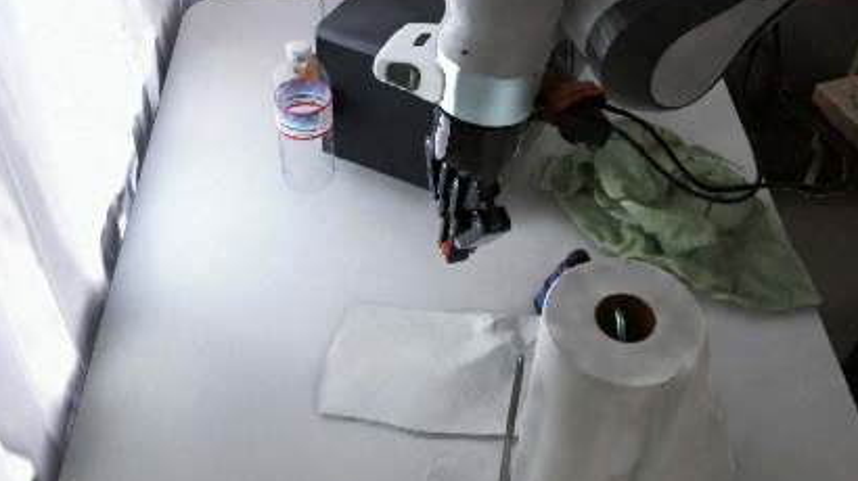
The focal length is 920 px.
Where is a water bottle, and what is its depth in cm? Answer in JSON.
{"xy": [308, 118], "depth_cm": 103.9}
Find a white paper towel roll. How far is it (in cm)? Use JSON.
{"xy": [597, 473], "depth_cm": 68.6}
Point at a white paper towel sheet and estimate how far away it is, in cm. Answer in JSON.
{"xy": [419, 354], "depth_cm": 96.9}
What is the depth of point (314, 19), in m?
1.39
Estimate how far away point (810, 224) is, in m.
2.24
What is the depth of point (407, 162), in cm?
110.1
